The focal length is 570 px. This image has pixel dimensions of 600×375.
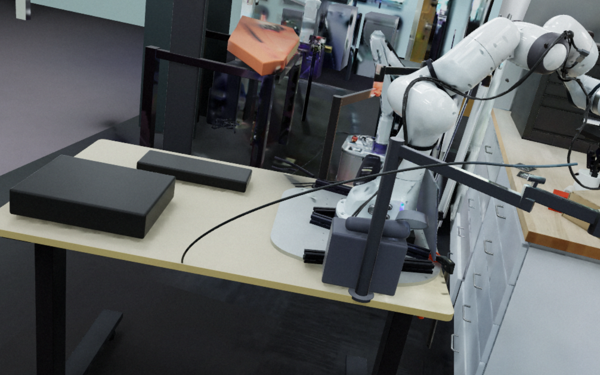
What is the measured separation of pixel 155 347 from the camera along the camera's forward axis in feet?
7.111

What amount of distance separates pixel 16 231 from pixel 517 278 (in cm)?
132.7

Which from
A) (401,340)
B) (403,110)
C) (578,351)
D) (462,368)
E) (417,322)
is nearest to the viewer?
(403,110)

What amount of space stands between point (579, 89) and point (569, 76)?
17.6cm

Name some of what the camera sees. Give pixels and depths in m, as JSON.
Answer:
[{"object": "drawer", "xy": [460, 356], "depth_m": 2.082}]

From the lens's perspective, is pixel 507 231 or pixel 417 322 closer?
pixel 507 231

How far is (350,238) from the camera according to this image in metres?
1.241

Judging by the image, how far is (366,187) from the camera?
1.518m

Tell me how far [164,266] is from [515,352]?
1.091 m

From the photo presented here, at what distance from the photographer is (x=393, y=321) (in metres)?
1.473

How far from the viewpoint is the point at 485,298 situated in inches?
75.80

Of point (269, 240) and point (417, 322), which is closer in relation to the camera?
point (269, 240)

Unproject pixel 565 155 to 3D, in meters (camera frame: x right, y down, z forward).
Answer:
(1.096, -0.130, 2.333)

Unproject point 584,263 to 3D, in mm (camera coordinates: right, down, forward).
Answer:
(787, 209, 1565)

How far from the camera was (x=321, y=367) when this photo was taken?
7.268ft

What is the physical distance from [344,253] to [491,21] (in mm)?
691

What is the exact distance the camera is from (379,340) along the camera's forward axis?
243.2 centimetres

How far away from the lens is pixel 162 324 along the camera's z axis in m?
2.300
